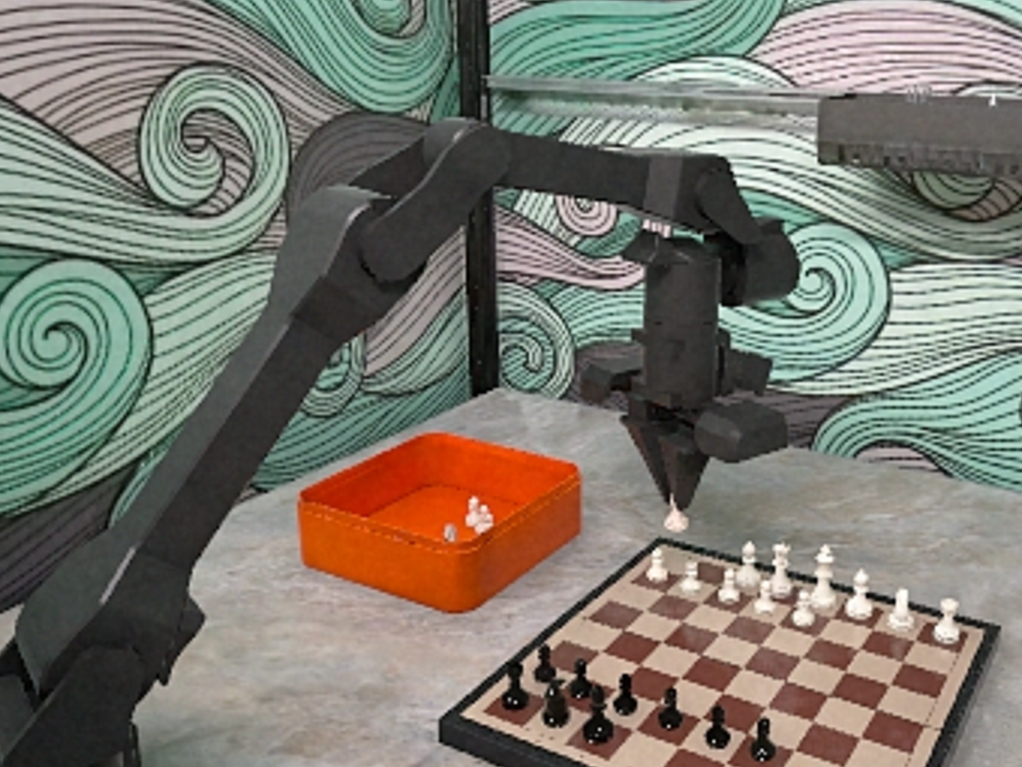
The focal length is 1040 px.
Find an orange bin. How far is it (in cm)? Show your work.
Position in the image: (365, 527)
Endpoints: (304, 489), (558, 549)
Span in the image = √((558 - 304)² + (549 - 489)²) = 261 px
True span ≈ 22.1 cm
Distance = focal length × true span / span in the image = 1040 × 22.1 / 261 = 88.1 cm
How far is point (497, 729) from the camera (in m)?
0.64
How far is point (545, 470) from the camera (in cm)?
95.5
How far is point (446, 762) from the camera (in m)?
0.63
